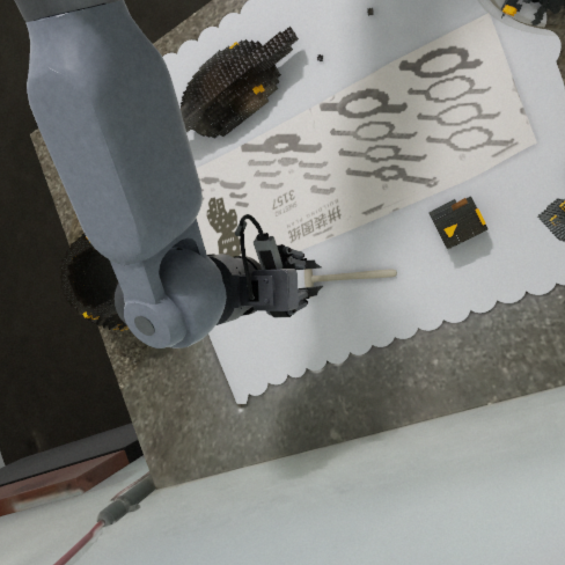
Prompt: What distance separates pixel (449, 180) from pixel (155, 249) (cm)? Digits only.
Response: 45.0

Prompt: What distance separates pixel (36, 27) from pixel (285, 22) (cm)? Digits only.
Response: 50.2

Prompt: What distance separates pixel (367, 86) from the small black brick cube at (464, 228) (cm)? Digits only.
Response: 24.5

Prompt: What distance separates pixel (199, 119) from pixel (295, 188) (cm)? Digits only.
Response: 17.9

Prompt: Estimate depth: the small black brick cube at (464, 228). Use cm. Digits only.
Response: 66.8

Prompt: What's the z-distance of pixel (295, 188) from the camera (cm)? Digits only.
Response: 77.3

